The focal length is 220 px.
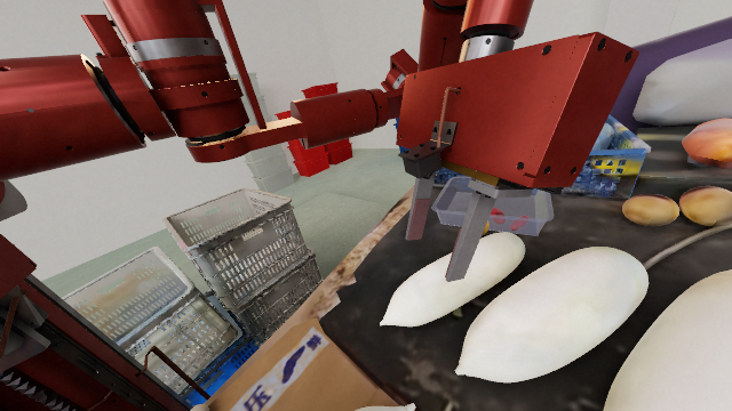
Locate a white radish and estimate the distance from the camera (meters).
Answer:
[603,292], 0.189 meters

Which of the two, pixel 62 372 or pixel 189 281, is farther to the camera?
pixel 189 281

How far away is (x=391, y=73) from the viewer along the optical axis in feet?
1.275

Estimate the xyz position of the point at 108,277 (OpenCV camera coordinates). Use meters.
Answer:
(-1.140, 0.321, 0.955)

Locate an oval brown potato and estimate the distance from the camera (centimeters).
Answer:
[716,206], 28.1 centimeters

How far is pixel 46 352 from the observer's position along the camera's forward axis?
350 millimetres

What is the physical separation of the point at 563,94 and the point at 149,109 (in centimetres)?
31.1

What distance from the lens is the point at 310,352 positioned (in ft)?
0.843

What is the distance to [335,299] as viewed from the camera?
330 millimetres

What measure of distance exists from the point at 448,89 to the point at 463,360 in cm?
22.7

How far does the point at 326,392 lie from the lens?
0.217 metres

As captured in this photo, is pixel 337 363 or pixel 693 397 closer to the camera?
pixel 693 397

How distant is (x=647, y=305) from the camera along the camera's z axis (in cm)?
22.9

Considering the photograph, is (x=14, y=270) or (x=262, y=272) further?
(x=262, y=272)

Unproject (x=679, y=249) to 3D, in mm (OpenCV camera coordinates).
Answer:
(405, 57, 278)

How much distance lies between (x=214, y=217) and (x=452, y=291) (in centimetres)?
139.1

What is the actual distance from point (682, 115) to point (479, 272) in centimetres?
66.0

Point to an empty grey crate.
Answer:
(214,323)

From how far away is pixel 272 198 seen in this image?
1088 mm

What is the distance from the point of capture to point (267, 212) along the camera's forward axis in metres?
0.886
